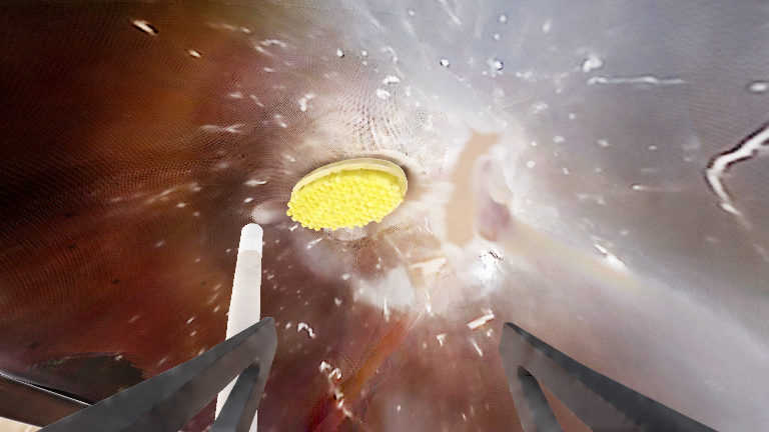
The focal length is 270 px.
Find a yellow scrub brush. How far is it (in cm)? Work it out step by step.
Pixel: (353, 180)
Opposite edges: (290, 200), (407, 188)
Span in the image = √((407 - 290)² + (200 - 188)²) = 118 px
Actual span ≈ 11.8 cm
Depth = focal length × actual span / span in the image = 270 × 11.8 / 118 = 27.0 cm
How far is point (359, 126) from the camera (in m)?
0.251
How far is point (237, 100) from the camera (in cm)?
21.7
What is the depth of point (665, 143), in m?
0.126
